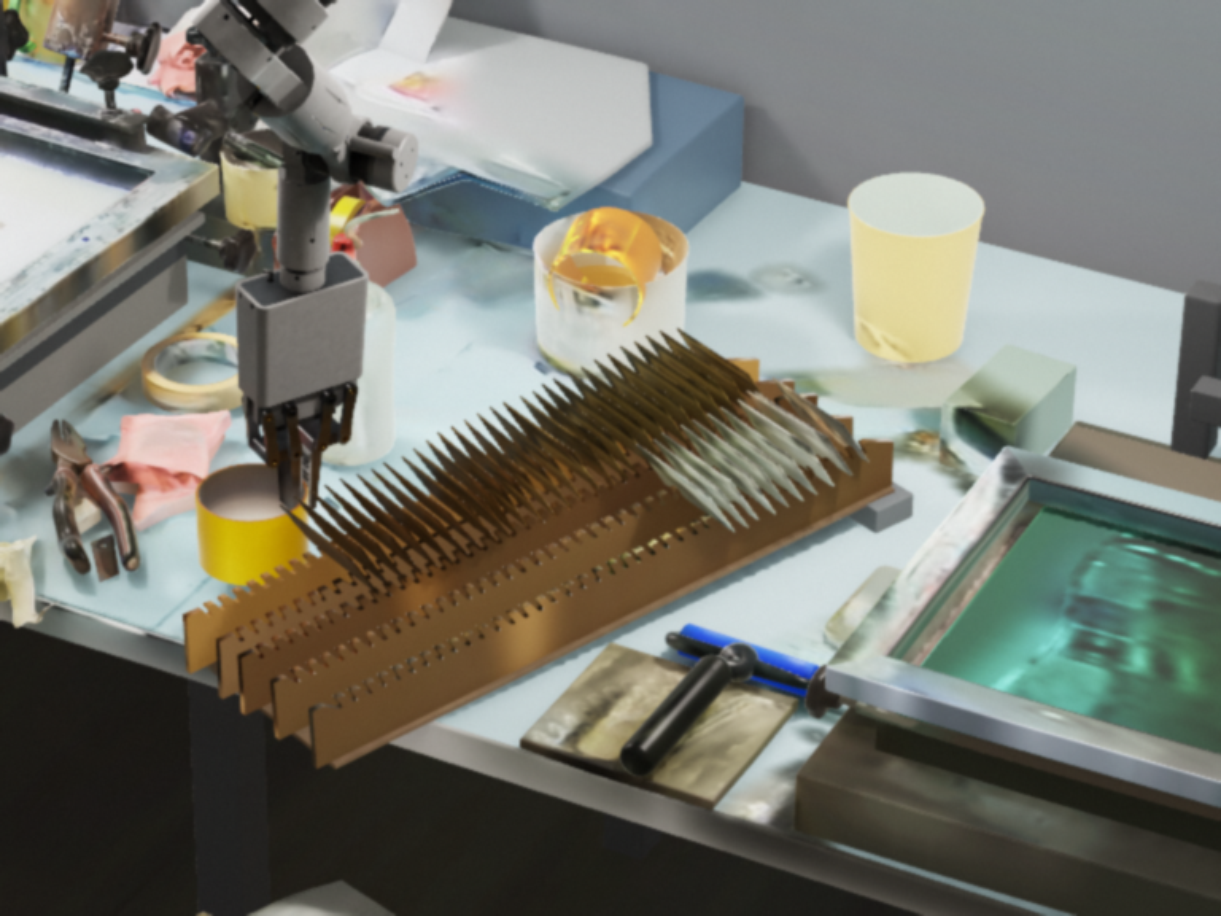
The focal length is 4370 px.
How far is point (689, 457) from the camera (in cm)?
345.1
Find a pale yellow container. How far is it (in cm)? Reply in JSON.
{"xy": [902, 266], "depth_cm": 371.8}
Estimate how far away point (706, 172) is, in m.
3.97
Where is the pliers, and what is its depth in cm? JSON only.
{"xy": [116, 508], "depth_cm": 351.3}
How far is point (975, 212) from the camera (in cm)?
376.7
